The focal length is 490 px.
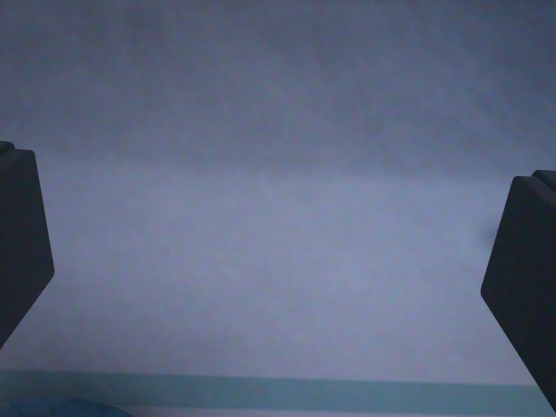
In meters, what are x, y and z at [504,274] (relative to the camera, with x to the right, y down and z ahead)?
(0.035, 0.010, 0.076)

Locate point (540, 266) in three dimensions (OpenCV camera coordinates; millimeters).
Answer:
(36, 8, 66)

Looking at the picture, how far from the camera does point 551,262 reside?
64 millimetres

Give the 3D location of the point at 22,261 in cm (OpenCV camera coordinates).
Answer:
(-3.7, 0.8, 7.0)

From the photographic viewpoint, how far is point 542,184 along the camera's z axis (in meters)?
0.071

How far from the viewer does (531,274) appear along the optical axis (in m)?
0.068

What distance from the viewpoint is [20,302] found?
0.230 feet

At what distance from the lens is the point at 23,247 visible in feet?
0.230

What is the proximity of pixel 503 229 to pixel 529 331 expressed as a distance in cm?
1.7

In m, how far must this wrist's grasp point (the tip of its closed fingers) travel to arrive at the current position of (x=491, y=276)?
0.037

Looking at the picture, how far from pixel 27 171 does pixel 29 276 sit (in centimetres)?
1.6

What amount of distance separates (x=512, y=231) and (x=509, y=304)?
1.1 centimetres

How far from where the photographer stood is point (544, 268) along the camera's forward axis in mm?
65

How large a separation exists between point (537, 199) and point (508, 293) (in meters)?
0.016

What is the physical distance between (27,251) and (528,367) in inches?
2.90

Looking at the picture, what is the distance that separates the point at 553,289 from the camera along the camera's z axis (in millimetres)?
63

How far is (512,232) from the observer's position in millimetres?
74

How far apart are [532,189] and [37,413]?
30.48 inches

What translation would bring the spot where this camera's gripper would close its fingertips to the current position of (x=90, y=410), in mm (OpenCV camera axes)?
(-283, 303, 658)

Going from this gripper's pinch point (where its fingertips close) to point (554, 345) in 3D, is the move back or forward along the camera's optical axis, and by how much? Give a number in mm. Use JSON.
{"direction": "back", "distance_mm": 16}

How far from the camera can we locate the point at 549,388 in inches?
2.46

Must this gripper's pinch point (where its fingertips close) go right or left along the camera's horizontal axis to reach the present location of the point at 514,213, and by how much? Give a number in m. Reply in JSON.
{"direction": "right", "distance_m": 0.036}
